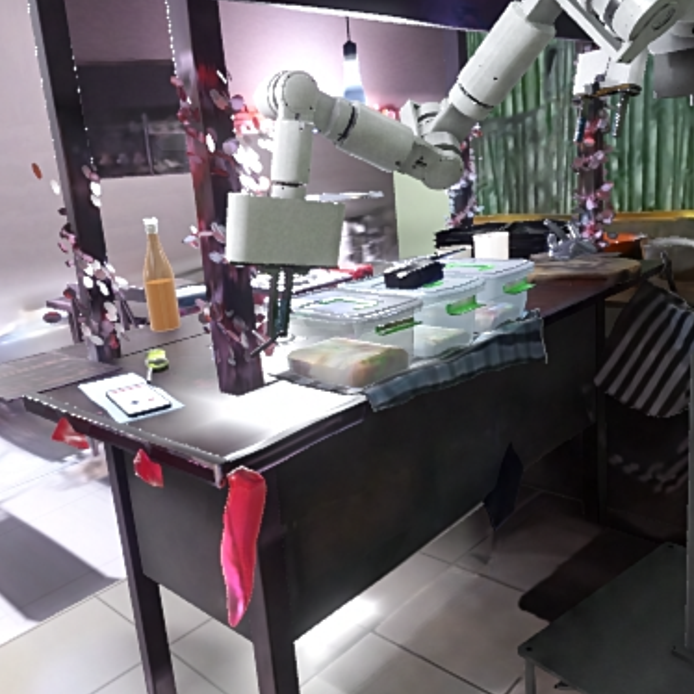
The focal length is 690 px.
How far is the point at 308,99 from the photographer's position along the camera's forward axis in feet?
2.915

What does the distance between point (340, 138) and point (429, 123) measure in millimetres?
185

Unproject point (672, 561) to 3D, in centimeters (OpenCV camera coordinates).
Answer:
(74.1, 49.0, 166.2)

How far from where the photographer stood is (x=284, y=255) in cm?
91.4

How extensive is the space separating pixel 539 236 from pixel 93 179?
1305 millimetres

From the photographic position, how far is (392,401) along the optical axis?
1112 mm

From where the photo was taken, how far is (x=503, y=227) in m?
2.309

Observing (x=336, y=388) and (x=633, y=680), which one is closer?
(x=336, y=388)

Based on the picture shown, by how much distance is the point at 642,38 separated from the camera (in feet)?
2.712

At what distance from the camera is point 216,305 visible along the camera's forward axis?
1118 mm

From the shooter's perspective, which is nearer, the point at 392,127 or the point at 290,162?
the point at 290,162

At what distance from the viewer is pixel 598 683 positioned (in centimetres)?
130.7

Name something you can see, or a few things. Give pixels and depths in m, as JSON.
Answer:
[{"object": "red cloth", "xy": [238, 581], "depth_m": 0.877}, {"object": "clear plastic container", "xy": [329, 351], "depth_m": 1.142}]

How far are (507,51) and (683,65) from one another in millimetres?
301

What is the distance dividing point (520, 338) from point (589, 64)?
0.653m

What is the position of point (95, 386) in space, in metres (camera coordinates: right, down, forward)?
(-0.477, 0.075, 1.274)

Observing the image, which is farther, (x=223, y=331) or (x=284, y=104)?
(x=223, y=331)

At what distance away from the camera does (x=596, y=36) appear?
854 millimetres
